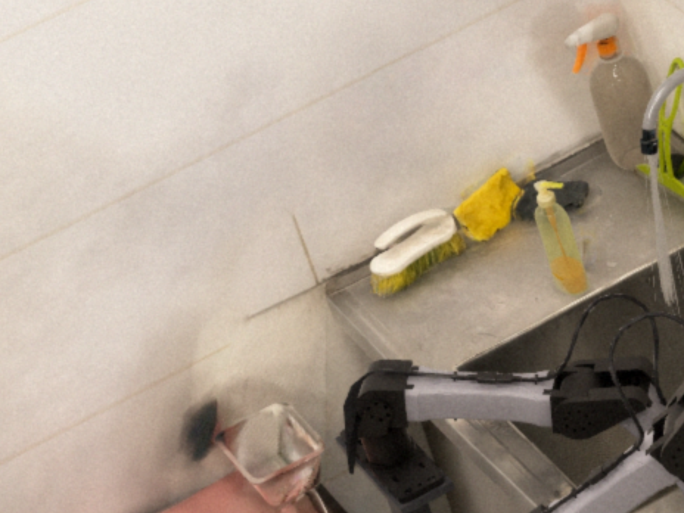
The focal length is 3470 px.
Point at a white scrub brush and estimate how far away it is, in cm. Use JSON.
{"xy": [407, 264], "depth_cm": 496.3}
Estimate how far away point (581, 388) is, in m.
4.519
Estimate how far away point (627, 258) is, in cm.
491.1
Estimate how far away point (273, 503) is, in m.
4.941
